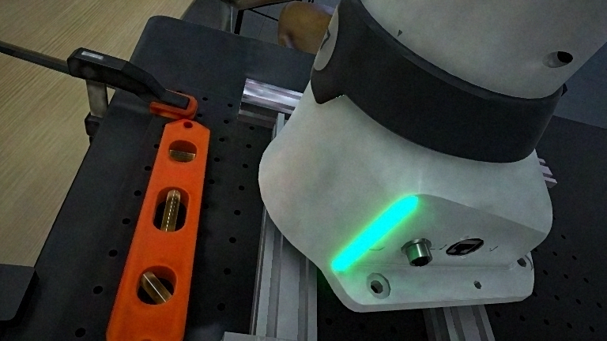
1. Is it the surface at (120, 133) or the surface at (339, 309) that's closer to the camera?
surface at (339, 309)
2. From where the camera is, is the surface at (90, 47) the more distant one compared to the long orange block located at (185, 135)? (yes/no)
Yes.
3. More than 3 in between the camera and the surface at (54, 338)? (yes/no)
Yes.
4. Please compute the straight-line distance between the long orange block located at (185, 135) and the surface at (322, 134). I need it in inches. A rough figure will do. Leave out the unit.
6
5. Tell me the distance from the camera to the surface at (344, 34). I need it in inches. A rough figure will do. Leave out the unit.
7
